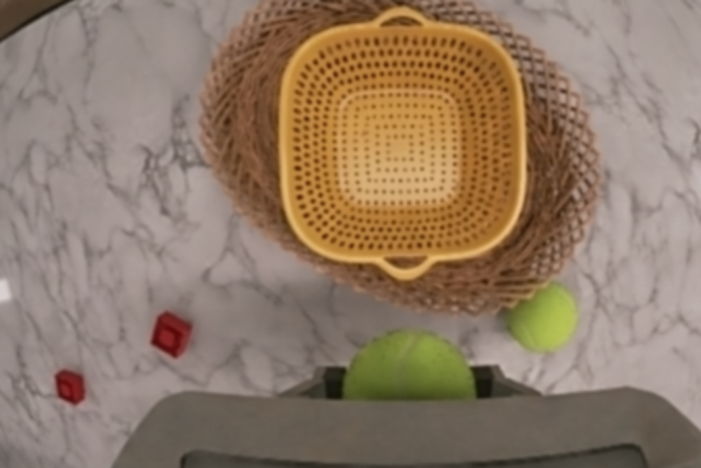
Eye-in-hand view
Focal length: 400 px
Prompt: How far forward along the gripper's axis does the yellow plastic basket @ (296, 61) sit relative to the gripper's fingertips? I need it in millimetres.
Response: The yellow plastic basket @ (296, 61) is 79 millimetres ahead.

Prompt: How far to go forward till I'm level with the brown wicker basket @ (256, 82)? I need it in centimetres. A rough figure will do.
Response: 14 centimetres or so.

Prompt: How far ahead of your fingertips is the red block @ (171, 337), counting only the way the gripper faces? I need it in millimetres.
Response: 129 millimetres.

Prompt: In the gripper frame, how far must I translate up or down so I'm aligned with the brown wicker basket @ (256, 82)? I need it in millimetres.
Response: In the gripper's frame, the vertical correction needed to align with the brown wicker basket @ (256, 82) is 181 millimetres up.

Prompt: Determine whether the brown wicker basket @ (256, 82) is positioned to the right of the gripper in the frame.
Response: No

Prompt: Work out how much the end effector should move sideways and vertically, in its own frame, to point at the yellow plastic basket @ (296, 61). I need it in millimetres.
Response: The sideways and vertical offset from the gripper's axis to the yellow plastic basket @ (296, 61) is 70 millimetres left and 177 millimetres up.

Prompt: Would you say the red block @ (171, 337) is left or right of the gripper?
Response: Should be left.

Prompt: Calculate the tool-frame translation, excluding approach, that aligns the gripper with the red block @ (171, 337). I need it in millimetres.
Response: To center the red block @ (171, 337) on the tool axis, the gripper moves 212 millimetres left and 38 millimetres down.

